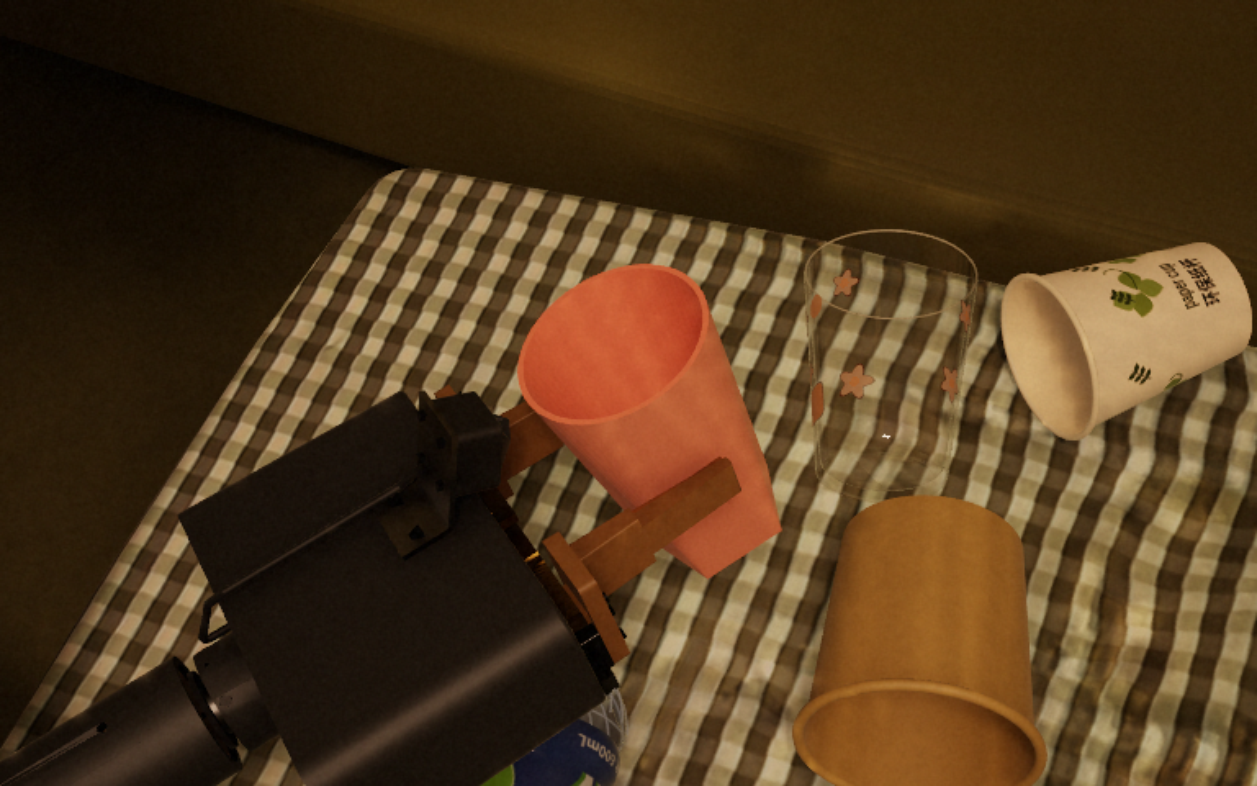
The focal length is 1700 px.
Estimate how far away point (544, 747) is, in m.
0.614
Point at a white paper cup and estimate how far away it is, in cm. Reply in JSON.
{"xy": [1072, 354], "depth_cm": 74.6}
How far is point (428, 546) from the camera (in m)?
0.527
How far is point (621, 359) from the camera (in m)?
0.578
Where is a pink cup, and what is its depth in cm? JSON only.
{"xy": [645, 347], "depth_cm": 57.7}
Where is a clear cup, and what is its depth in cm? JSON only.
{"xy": [887, 334], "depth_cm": 69.3}
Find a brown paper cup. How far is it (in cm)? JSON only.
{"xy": [915, 714], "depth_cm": 66.7}
